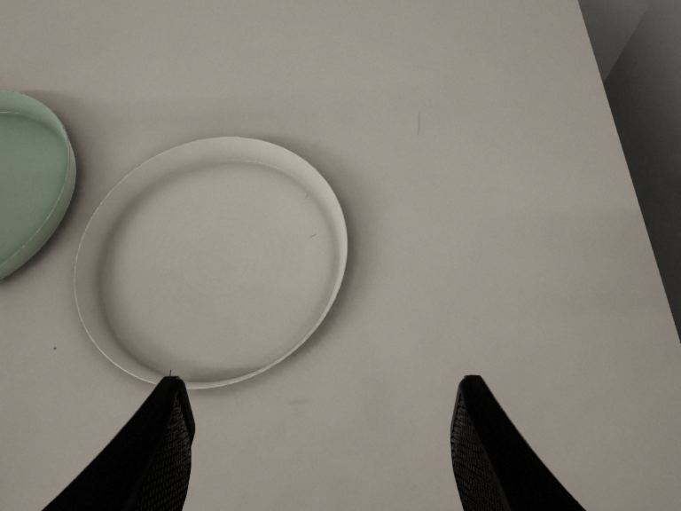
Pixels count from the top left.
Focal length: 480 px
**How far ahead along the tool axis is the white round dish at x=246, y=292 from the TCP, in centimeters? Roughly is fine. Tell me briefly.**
Close to 18 cm.

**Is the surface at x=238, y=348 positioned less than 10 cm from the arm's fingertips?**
No.

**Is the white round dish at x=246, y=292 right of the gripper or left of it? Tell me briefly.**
Confirmed: left.

